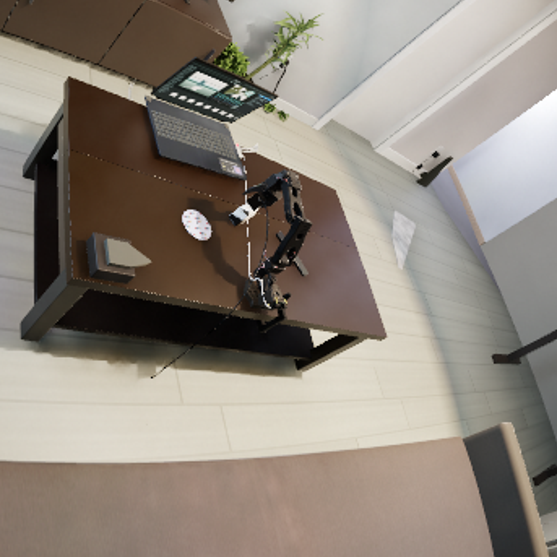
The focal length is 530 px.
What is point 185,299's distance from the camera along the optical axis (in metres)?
1.309

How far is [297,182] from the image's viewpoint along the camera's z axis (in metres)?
1.464

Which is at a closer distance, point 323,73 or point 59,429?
point 59,429

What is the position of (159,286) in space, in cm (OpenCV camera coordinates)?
(-28.6, 2.0, 126.6)

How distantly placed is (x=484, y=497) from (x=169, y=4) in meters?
2.367

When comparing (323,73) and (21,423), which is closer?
(21,423)

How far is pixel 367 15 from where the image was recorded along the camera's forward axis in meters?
2.764

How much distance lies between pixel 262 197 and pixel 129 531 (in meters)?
0.954

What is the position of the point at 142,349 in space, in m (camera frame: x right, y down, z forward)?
(-0.429, 0.227, 1.634)

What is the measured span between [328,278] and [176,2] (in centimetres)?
133.9

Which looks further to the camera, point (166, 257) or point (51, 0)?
point (51, 0)

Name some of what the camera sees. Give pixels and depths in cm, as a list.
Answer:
- laptop (174, 143): 156.5 cm
- tall plant (288, 46): 264.5 cm

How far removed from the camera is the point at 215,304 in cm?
137.6

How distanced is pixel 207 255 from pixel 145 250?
0.683 feet

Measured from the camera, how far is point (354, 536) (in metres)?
1.294

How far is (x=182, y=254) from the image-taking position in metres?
1.381

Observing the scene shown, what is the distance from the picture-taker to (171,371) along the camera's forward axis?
66.06 inches

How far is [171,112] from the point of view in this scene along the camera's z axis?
1637 mm
